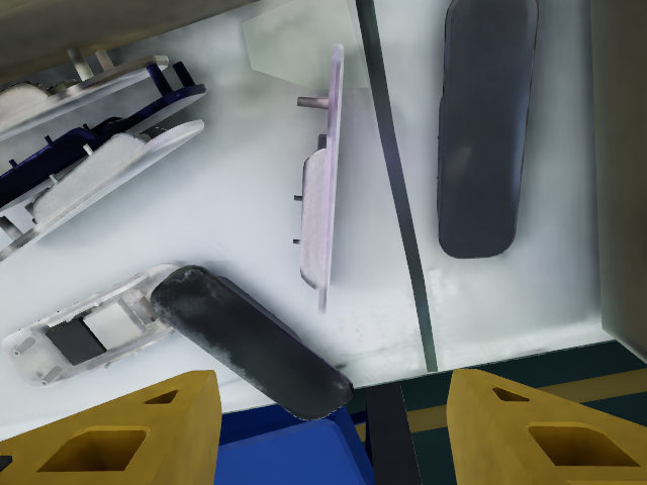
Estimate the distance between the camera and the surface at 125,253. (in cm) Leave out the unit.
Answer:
19.3
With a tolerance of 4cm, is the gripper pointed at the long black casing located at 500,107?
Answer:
no
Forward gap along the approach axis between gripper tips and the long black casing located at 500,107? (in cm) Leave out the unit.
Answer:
9.8
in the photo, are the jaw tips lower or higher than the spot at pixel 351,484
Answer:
higher
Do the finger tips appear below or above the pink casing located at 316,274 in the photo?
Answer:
below
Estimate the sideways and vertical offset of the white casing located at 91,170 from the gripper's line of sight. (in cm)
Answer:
left 8.2; up 1.5
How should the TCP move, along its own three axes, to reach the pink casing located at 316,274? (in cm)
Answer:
left 0.5; down 2.3; forward 7.3
